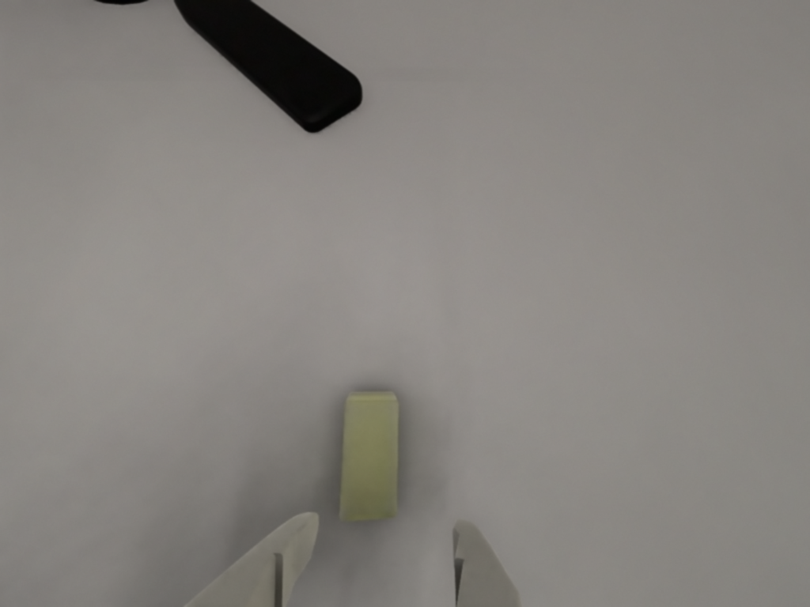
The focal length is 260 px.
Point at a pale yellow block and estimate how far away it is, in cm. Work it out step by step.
Location: (363, 466)
Edge pixels: (342, 456), (397, 456)
Span in the image = 397 - 342 = 55 px
Real span: about 2.0 cm
Distance from the camera = focal length * real span / span in the image = 260 * 2.0 / 55 = 9.5 cm
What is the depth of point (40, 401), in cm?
10.0
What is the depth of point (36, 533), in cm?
9.4
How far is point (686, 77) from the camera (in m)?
0.172
